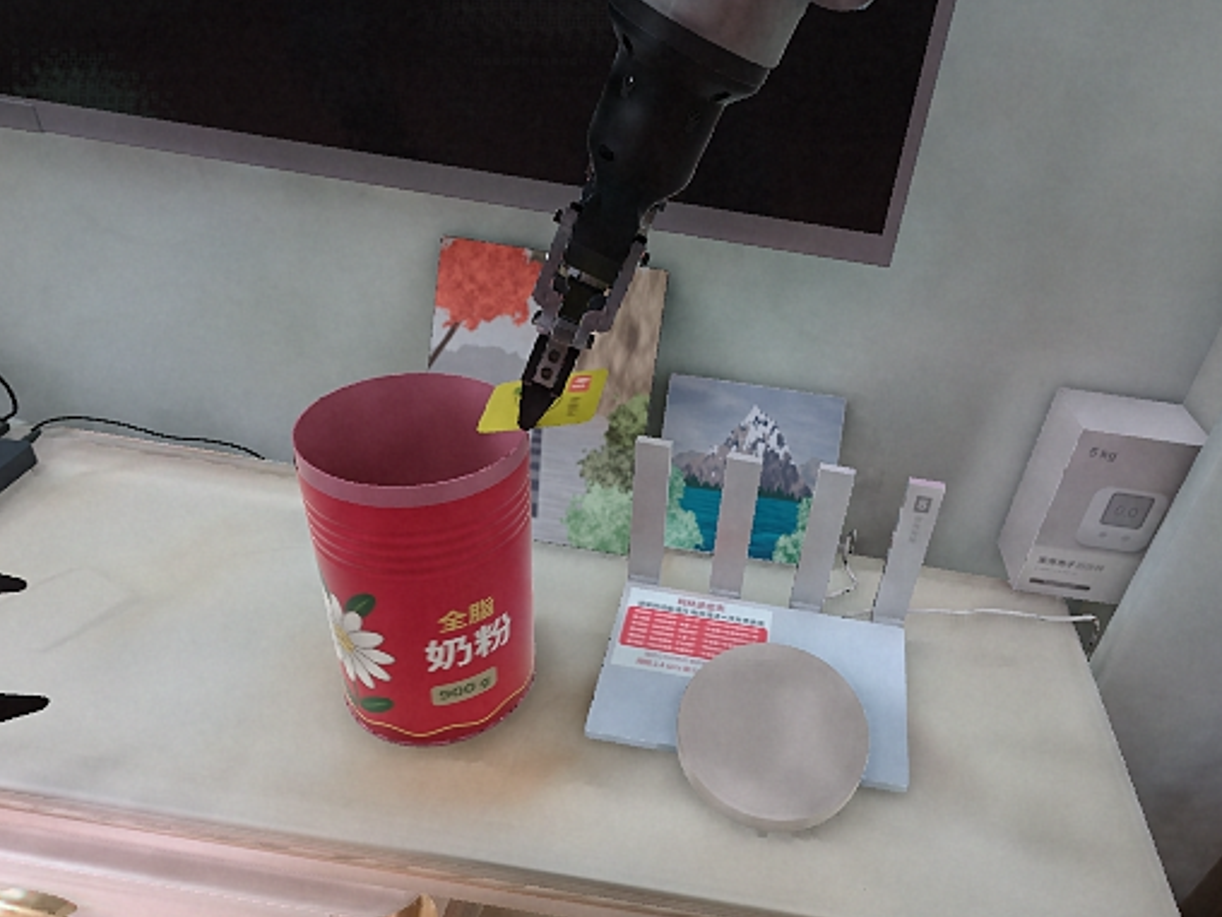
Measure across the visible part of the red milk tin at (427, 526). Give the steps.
Real size ≈ 24.3 cm
Edge pixels: (395, 373), (473, 736)
Apparent size = √((473 - 395)² + (736 - 373)²) = 371 px
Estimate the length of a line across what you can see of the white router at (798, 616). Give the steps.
Real size ≈ 22.4 cm
Edge pixels: (623, 587), (903, 634)
Apparent size = √((903 - 623)² + (634 - 587)²) = 284 px
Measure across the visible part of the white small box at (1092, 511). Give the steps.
Real size ≈ 18.9 cm
Edge pixels: (1059, 596), (1138, 399)
Apparent size = √((1138 - 1059)² + (596 - 399)²) = 212 px
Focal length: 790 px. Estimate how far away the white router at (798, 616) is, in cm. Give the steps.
Depth = focal length · real size / apparent size = 790 · 22.4 / 284 = 62.3 cm
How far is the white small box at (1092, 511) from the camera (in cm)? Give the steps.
Depth = focal length · real size / apparent size = 790 · 18.9 / 212 = 70.4 cm
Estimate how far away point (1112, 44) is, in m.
0.55
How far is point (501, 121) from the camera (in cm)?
52.3
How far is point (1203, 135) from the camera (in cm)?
58.0
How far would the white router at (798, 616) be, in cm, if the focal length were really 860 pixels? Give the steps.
Depth = focal length · real size / apparent size = 860 · 22.4 / 284 = 67.8 cm
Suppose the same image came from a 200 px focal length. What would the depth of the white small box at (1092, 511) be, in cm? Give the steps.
Depth = focal length · real size / apparent size = 200 · 18.9 / 212 = 17.8 cm
